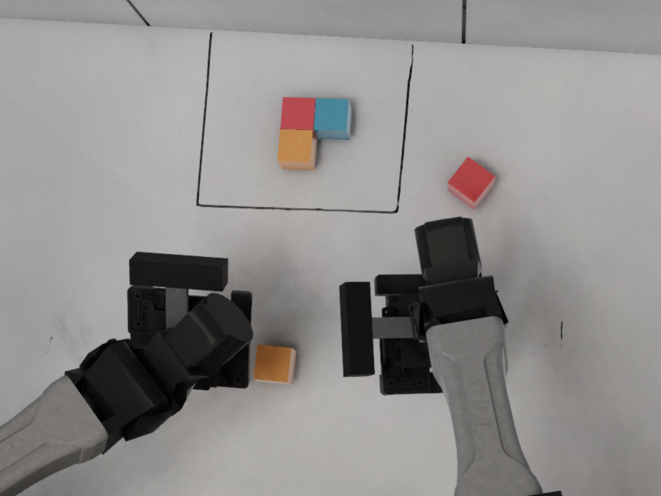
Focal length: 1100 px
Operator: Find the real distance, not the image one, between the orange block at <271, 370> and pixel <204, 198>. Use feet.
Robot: 0.8 ft.
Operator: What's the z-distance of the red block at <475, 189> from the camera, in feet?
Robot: 4.2 ft.
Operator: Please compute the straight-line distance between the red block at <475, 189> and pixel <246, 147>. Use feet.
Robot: 1.0 ft.
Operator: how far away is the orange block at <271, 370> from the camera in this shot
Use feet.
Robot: 4.2 ft.
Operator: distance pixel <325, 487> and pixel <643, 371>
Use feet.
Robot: 1.3 ft.
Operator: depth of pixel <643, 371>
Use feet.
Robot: 4.1 ft.
